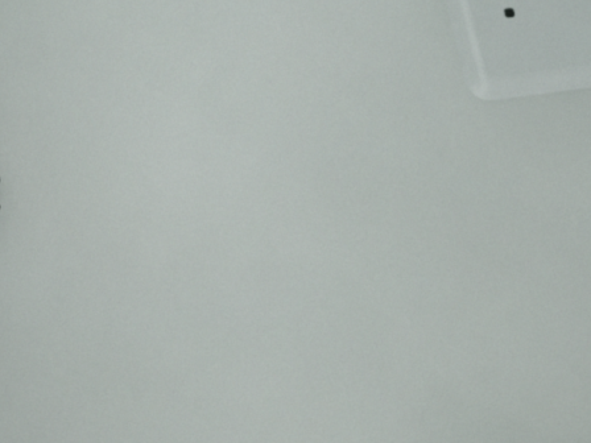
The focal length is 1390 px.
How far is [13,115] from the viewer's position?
63.7 centimetres

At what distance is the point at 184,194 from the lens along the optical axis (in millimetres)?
653

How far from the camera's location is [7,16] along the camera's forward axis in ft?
2.121

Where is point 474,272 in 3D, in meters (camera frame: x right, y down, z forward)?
(0.087, 0.024, 0.686)

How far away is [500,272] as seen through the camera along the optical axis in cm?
69.0

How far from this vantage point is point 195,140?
66.0cm

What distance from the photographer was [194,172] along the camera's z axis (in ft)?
2.154

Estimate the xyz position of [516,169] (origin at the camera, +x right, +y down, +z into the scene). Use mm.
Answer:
(111, -26, 705)

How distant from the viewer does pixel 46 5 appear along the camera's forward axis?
0.653 m

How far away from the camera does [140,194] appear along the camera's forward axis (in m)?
0.647

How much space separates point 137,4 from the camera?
667 millimetres

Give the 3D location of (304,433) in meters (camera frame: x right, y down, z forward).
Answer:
(0.004, 0.097, 0.645)
